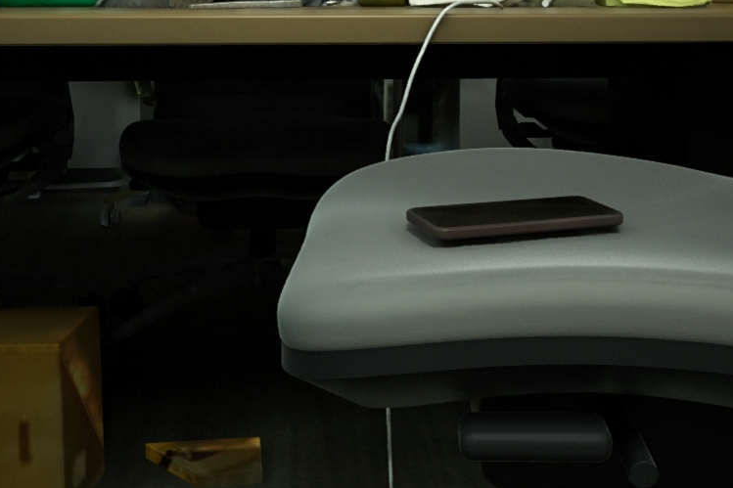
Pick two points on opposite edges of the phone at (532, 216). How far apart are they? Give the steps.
Physical size ≈ 15.4 cm
Edge pixels: (413, 225), (615, 210)
Size in the image = √((615 − 413)² + (225 − 210)²) = 203 px
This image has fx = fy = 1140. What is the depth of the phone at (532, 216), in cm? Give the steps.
Depth = focal length × physical size / size in the image = 1140 × 15.4 / 203 = 86.5 cm
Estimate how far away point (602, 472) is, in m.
0.799
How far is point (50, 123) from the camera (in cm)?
204.6
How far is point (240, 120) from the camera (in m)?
2.320
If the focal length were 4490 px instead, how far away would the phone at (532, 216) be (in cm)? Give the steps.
Depth = focal length × physical size / size in the image = 4490 × 15.4 / 203 = 340.6 cm
